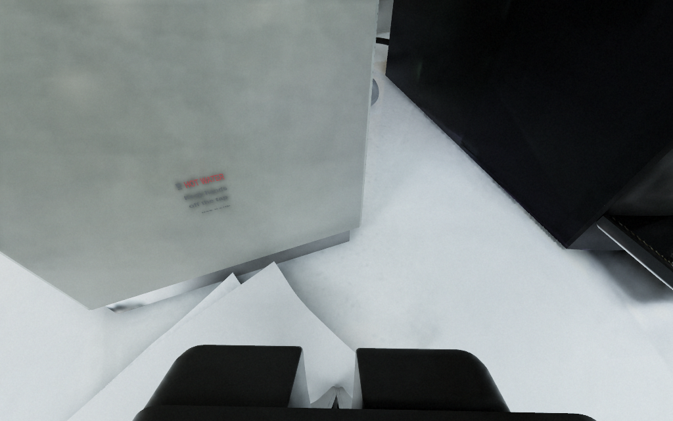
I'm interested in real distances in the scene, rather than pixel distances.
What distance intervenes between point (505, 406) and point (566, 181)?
0.712 ft

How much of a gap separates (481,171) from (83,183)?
284 millimetres

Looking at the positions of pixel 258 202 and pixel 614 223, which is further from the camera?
pixel 614 223

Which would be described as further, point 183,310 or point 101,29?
point 183,310

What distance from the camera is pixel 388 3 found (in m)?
0.470

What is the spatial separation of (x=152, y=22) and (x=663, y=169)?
0.792 ft

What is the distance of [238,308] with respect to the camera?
0.593 feet

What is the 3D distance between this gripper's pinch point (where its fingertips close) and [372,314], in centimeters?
5.9

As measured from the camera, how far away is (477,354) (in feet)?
0.586

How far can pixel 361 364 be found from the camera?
0.150 feet

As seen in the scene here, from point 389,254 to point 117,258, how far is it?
16.6cm

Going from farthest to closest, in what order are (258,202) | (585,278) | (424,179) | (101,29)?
(424,179)
(585,278)
(258,202)
(101,29)

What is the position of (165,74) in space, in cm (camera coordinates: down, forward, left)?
(-4.7, 10.6, 6.0)

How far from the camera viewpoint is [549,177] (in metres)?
0.217

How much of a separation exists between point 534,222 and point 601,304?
0.069 metres

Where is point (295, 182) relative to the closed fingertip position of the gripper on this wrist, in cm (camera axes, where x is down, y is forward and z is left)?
(-10.2, 2.0, 2.2)

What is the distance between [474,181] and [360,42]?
0.193m

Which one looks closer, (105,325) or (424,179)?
(105,325)

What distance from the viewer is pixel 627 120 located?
0.542 feet

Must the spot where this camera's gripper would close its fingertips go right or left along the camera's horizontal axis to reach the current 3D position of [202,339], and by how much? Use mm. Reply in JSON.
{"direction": "left", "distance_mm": 76}

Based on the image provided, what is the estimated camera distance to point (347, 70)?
0.129m

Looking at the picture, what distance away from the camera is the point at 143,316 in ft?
0.644

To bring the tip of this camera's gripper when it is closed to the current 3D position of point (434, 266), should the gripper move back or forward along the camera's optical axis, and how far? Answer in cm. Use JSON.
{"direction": "forward", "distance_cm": 7.2}

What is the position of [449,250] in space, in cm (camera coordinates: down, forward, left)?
(3.0, 22.5, -8.3)

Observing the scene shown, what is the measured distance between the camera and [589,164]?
19.0cm

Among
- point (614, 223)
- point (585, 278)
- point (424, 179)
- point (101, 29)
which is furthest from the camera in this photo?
point (424, 179)

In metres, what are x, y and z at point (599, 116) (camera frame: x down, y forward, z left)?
(-0.055, 0.177, -0.152)
